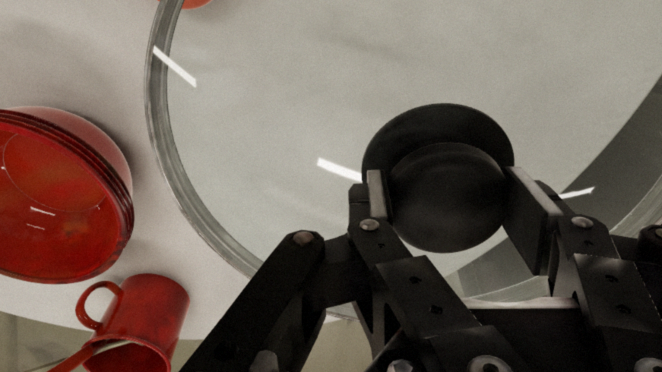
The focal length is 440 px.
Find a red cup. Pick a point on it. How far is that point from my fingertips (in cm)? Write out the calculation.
Where the fingertips would meet: pixel (439, 188), depth ≈ 16.8 cm
Red cup: pixel (153, 303), depth ≈ 43.9 cm
Ahead = object depth - fingertip depth = 43.9 - 16.8 = 27.1 cm
Right of the fingertips ≈ -21.9 cm
Down from the fingertips ≈ 14.5 cm
Total distance = sqrt(ahead^2 + right^2 + down^2) = sqrt(27.1^2 + (-21.9)^2 + 14.5^2) = 37.7 cm
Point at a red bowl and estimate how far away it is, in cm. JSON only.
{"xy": [51, 209], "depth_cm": 40.0}
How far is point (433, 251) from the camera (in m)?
0.164
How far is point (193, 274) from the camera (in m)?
0.470
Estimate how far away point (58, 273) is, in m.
0.376
